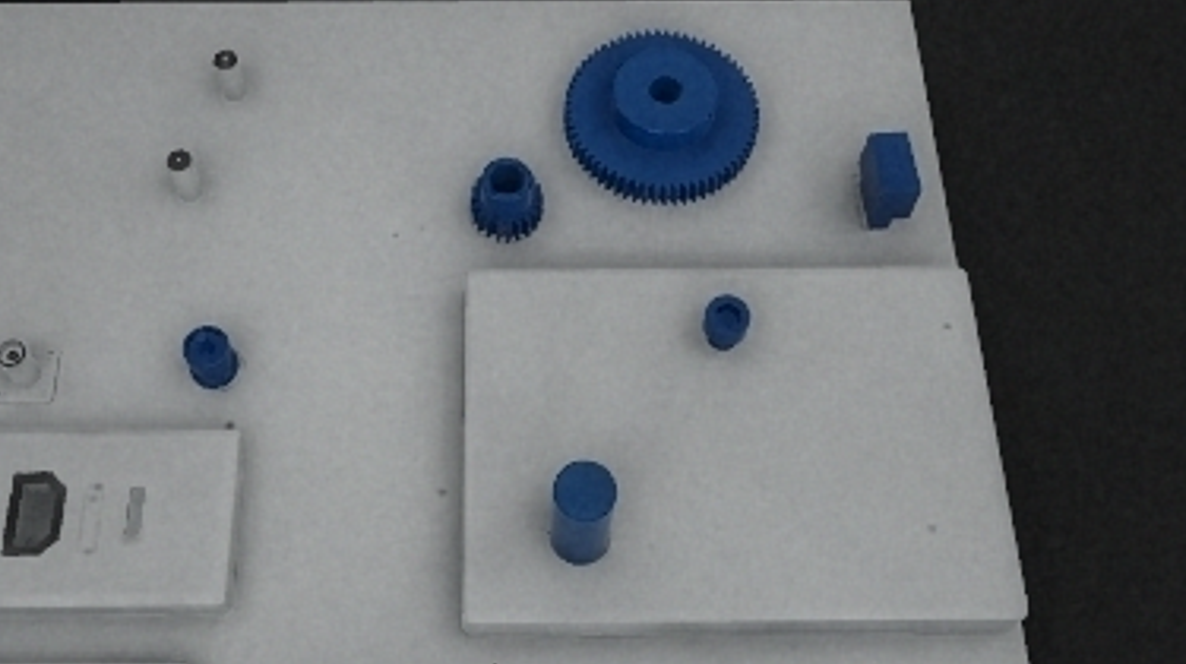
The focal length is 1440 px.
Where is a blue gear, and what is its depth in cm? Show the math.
Position in the image: (646, 93)
Edges: (563, 116), (759, 116)
Span in pixels = 759 - 563 = 196 px
Physical span ≈ 6.3 cm
Depth = focal length * physical span / span in pixels = 1440 * 6.3 / 196 = 46.3 cm
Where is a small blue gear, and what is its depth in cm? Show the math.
Position in the image: (517, 194)
Edges: (507, 158), (507, 243)
Span in pixels = 243 - 158 = 85 px
Physical span ≈ 2.7 cm
Depth = focal length * physical span / span in pixels = 1440 * 2.7 / 85 = 45.7 cm
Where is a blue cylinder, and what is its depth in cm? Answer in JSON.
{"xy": [589, 491], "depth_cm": 36.0}
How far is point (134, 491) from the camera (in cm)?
40.3
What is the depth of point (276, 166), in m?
0.46
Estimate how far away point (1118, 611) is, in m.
0.40
